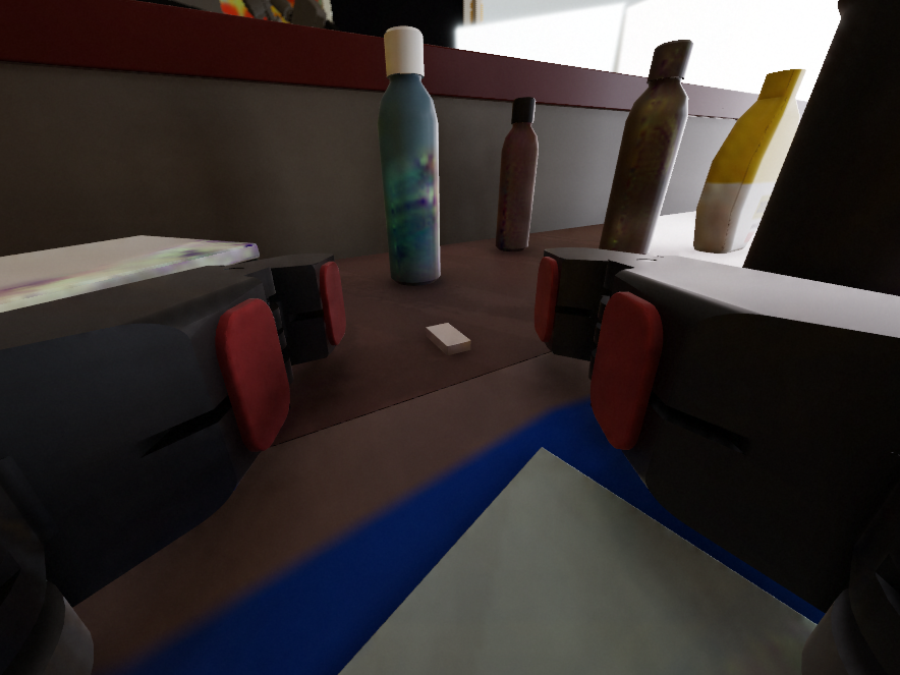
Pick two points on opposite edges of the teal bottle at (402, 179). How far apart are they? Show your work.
True span ≈ 4.5 cm
Edges: (381, 181), (438, 177)
Span in pixels = √((438 − 381)² + (181 − 177)²) = 57 px
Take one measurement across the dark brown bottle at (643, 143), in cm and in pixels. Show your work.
True span ≈ 5.2 cm
Edges: (622, 138), (676, 153)
Span in pixels = √((676 − 622)² + (153 − 138)²) = 56 px
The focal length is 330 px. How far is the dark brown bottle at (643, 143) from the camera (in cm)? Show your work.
Distance from the camera = focal length × true span / span in pixels = 330 × 5.2 / 56 = 30.6 cm
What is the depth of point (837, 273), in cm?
8.8
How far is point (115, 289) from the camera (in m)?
0.08
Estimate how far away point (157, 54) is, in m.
0.26
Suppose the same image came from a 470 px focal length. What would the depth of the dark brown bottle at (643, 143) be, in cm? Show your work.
Distance from the camera = focal length × true span / span in pixels = 470 × 5.2 / 56 = 43.6 cm
